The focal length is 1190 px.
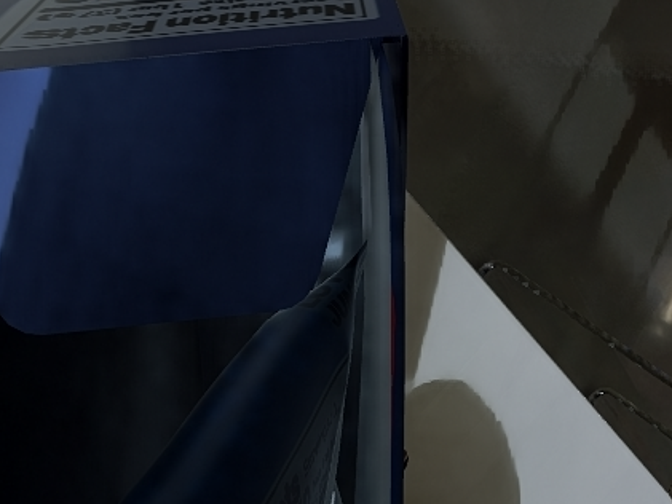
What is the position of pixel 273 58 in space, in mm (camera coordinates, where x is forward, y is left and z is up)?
(88, 5, 14)

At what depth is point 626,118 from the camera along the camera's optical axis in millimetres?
1964

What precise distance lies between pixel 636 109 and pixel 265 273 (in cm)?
197.2

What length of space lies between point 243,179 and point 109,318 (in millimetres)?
15

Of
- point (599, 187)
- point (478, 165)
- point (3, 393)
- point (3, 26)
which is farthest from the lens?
point (599, 187)

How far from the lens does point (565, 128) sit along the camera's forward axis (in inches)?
71.95

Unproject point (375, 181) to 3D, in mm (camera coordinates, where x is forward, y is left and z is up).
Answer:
(81, -3, 5)

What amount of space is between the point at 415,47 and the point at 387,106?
1453 mm

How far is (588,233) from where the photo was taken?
196.0 centimetres

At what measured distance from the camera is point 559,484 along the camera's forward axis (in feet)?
1.367

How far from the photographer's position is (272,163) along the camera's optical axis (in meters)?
0.090

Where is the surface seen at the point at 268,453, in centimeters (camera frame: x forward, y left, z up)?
(12.0, 0.7, -2.0)

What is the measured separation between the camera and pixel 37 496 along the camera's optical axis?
0.444ft

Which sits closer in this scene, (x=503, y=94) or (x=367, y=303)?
(x=367, y=303)

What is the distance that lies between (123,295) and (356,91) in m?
0.024

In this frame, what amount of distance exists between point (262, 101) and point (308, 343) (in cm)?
5.5

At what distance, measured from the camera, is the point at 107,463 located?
0.558 ft

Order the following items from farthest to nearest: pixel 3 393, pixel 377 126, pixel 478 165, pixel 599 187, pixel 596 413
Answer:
pixel 599 187 > pixel 478 165 > pixel 596 413 > pixel 3 393 > pixel 377 126

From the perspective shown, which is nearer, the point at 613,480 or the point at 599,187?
the point at 613,480

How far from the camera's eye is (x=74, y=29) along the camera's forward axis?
3.89 inches

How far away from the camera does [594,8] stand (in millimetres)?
1807

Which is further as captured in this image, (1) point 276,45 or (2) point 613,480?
(2) point 613,480

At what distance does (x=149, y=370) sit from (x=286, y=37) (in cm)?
12.2
